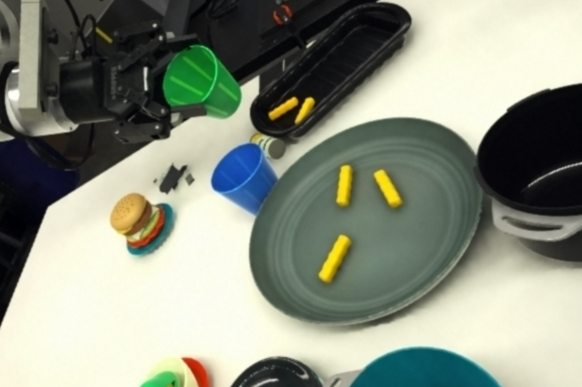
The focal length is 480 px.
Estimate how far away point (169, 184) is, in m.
0.84
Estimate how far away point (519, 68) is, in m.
0.51
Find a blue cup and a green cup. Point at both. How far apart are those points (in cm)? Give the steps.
Blue cup: pixel (256, 174), depth ≈ 56.4 cm
Green cup: pixel (186, 74), depth ≈ 60.2 cm
Difference across the image ≈ 15.5 cm
Depth difference = 60.2 - 56.4 = 3.8 cm
Distance = √(difference across the image² + depth difference²) = √(15.5² + 3.8²) = 16.0 cm
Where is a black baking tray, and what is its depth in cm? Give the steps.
Location: (359, 43)
Edges: (261, 132), (399, 6)
Apparent size = √((399 - 261)² + (132 - 6)²) = 187 px
Real size ≈ 25.6 cm
Depth = focal length · real size / apparent size = 480 · 25.6 / 187 = 65.7 cm
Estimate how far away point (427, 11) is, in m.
0.66
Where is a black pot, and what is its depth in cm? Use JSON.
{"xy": [563, 169], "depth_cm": 41.0}
